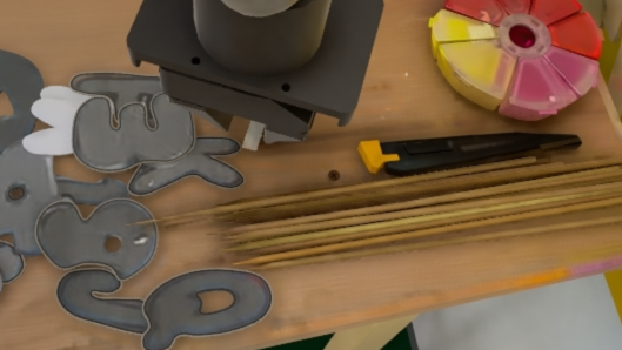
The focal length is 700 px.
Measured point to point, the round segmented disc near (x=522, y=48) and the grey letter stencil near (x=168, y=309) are 255 millimeters apart.
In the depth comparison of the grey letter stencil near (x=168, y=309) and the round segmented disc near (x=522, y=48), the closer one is the grey letter stencil.
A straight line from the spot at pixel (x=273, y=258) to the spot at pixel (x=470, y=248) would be 111 millimeters long.
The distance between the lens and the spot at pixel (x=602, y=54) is 545 millimeters.
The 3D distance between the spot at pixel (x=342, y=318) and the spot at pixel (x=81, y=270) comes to 138 millimeters.
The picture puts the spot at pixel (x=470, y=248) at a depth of 392 millimeters.
